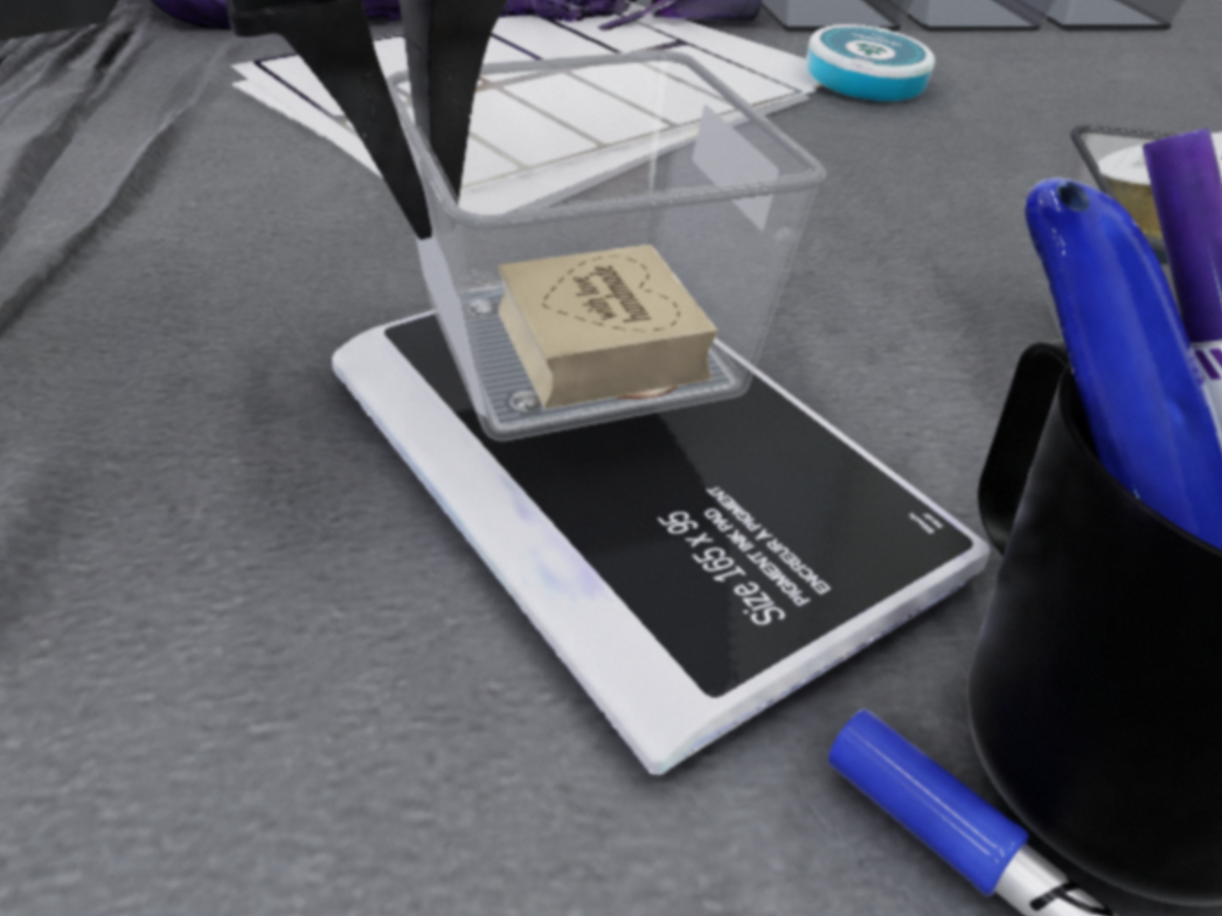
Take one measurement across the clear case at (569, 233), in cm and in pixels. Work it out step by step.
Actual size ~ 11.4 cm
Endpoints: (421, 261), (818, 187)
Size in pixels = sqrt((818 - 421)**2 + (261 - 187)**2) = 404 px
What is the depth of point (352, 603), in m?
0.298
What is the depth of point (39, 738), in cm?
25.7
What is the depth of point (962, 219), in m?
0.522
